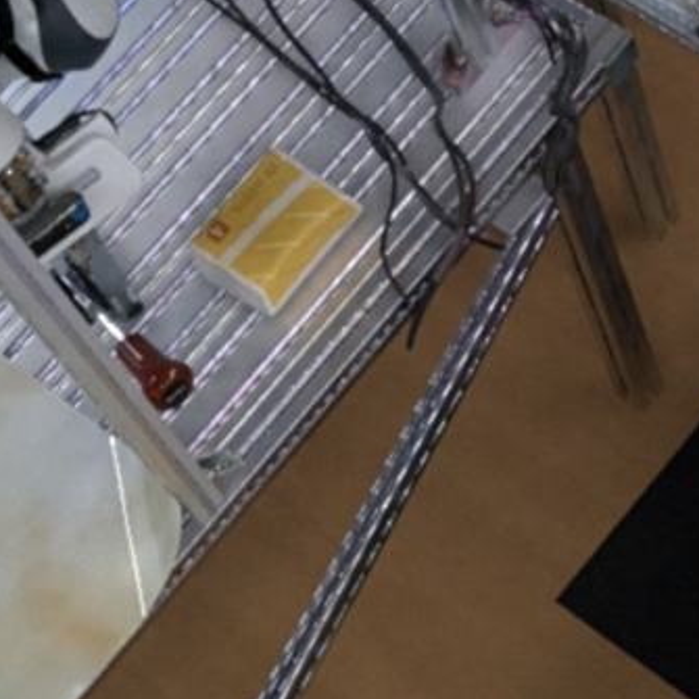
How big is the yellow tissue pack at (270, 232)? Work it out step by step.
Physical size ≈ 13.1 cm
Opposite edges: (223, 289), (319, 175)
Apparent size = √((319 - 223)² + (289 - 175)²) = 149 px
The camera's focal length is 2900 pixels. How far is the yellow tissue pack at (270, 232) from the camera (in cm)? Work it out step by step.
Distance = focal length × physical size / apparent size = 2900 × 13.1 / 149 = 255.0 cm
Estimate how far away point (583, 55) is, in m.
2.605
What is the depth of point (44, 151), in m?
2.405
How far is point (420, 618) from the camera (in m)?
3.175
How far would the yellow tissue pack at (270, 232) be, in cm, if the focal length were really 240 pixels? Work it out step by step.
Distance = focal length × physical size / apparent size = 240 × 13.1 / 149 = 21.1 cm
